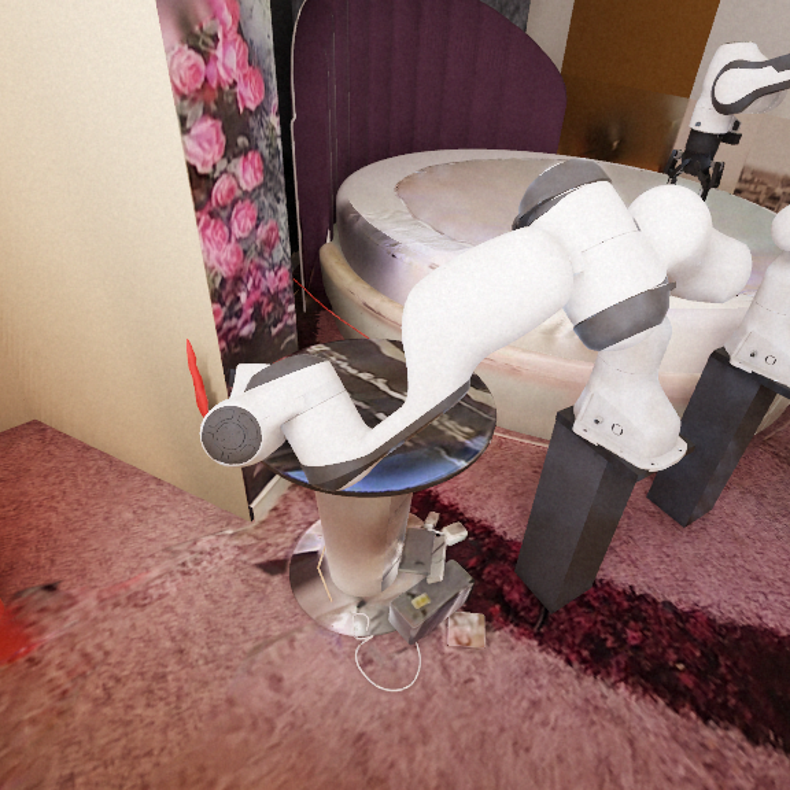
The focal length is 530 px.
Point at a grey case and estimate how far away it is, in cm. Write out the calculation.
Pixel: (460, 586)
Endpoints: (395, 628), (467, 572)
Span in pixels = sqrt((467 - 395)**2 + (628 - 572)**2) = 91 px
Physical span ~ 20.8 cm
Distance = focal length * physical span / span in pixels = 530 * 20.8 / 91 = 121.1 cm
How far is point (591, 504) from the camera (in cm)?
105.7
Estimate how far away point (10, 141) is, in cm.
104.5
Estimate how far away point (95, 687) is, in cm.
105.0
